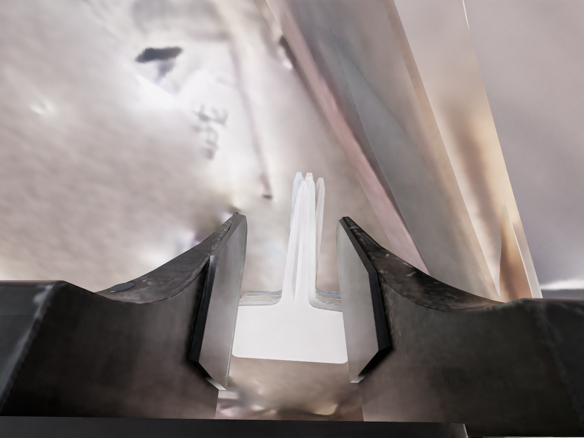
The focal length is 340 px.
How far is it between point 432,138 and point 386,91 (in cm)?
1.6

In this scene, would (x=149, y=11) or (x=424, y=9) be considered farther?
(x=149, y=11)

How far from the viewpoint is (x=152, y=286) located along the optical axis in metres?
0.075

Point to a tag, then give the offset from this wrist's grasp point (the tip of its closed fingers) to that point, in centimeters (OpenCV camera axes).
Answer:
[271,327], offset (-1.0, 5.7, 2.8)

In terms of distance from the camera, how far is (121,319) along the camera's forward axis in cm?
4.7

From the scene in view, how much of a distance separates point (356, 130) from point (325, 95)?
0.019 m

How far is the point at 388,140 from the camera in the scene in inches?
3.50

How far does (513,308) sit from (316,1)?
0.083 m

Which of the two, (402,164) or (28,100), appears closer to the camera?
(402,164)

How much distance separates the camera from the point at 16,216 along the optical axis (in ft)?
0.527

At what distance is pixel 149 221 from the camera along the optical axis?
160 mm

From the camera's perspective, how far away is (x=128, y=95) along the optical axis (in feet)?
0.448

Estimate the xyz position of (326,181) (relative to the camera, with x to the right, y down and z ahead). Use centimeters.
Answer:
(1.5, -1.7, 15.0)

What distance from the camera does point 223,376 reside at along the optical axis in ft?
0.366

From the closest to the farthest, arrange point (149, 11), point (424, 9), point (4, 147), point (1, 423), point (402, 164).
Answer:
point (1, 423), point (424, 9), point (402, 164), point (149, 11), point (4, 147)

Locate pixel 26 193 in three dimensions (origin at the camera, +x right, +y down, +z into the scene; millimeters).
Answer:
(-122, -12, 156)

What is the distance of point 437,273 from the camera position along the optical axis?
4.17 inches

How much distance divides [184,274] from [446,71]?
0.244 feet
